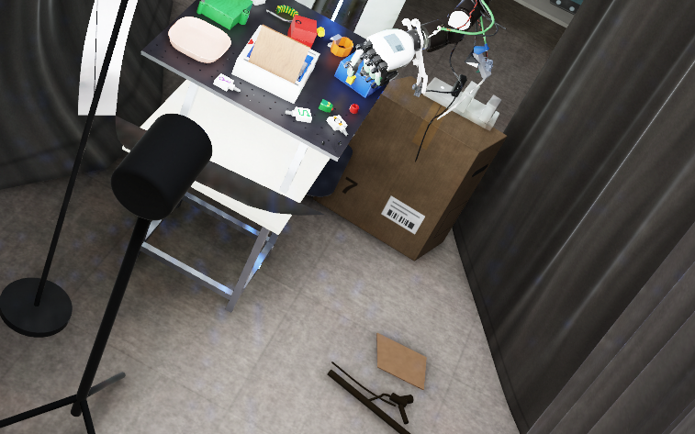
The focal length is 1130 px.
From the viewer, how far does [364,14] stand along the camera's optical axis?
126.80 inches

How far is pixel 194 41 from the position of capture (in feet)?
8.552

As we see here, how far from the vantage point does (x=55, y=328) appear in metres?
2.816

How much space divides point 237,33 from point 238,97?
246 millimetres

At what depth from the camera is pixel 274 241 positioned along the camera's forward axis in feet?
10.655

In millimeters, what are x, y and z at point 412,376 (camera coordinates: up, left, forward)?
(-447, -182, 3166)

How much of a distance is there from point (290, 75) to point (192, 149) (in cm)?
63.8

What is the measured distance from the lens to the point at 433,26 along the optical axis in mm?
2503

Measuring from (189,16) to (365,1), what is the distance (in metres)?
0.718

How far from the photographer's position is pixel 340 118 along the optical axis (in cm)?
258.5

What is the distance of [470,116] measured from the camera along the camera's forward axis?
3311 mm

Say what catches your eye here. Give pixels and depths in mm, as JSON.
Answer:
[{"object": "wooden lid", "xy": [280, 50], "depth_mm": 2514}, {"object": "green box", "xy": [226, 15], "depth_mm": 2676}, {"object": "pink dish", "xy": [201, 47], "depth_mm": 2602}]

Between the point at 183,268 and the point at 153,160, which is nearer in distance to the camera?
the point at 153,160

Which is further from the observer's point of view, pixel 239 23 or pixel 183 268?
pixel 183 268

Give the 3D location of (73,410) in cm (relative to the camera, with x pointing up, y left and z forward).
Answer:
(-41.6, 58.7, 243.1)

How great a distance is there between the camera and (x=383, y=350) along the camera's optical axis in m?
3.197

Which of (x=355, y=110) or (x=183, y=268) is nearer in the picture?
(x=355, y=110)

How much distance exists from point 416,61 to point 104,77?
680 millimetres
